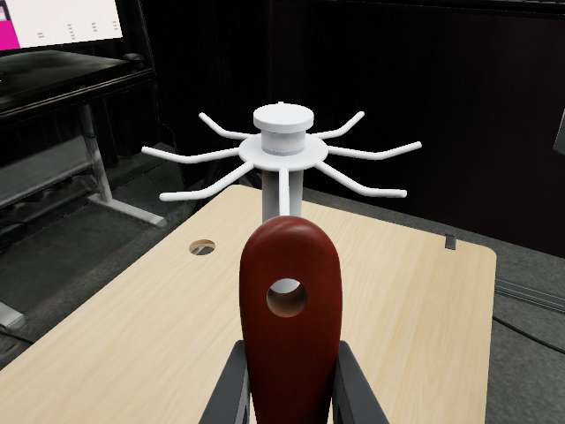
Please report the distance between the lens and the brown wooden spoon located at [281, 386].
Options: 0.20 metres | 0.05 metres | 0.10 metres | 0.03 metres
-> 0.10 metres
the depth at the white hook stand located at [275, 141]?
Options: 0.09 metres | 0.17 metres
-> 0.17 metres
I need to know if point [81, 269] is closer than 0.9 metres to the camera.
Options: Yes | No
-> No
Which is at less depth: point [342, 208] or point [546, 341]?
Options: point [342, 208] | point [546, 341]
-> point [546, 341]
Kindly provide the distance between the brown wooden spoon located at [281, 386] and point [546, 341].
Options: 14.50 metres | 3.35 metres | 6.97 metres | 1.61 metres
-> 1.61 metres
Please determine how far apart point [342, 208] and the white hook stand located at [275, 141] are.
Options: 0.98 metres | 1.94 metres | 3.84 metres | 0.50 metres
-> 1.94 metres
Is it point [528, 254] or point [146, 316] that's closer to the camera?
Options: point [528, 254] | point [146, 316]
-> point [146, 316]
